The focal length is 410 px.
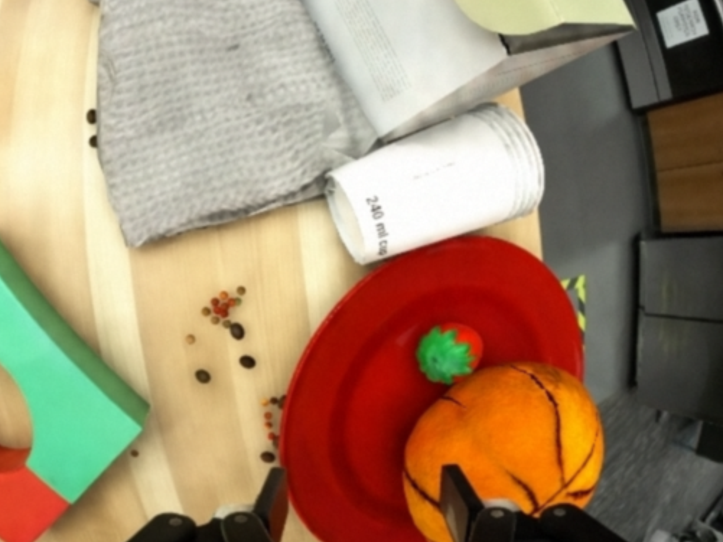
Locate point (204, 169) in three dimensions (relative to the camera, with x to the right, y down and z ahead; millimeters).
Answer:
(-86, -55, 208)

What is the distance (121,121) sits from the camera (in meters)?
0.19

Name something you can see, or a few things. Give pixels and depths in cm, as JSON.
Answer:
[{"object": "grey cloth", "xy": [192, 51], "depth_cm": 18.9}, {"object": "small toy fruit", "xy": [450, 351], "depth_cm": 24.1}, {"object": "white cup", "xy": [475, 183], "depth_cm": 21.0}, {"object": "large green block", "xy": [77, 381], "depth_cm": 16.9}]

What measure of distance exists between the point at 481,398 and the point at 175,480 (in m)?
0.20

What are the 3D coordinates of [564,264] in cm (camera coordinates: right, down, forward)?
(92.3, -1.9, 169.8)

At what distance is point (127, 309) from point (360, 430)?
0.17m

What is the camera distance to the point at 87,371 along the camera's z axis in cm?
17.6

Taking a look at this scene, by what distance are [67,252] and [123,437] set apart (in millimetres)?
110

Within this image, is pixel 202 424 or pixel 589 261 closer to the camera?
pixel 202 424

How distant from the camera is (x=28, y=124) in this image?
18.0cm

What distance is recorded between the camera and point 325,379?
23.7 centimetres

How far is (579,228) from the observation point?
68.24 inches

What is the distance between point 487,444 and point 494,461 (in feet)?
0.04

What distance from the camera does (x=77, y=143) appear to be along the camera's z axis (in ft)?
0.64

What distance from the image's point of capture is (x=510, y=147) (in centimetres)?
21.3

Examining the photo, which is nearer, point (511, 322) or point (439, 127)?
point (439, 127)

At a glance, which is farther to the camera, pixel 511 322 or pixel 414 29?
pixel 511 322

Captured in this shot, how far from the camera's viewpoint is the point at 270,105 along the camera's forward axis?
0.22 m
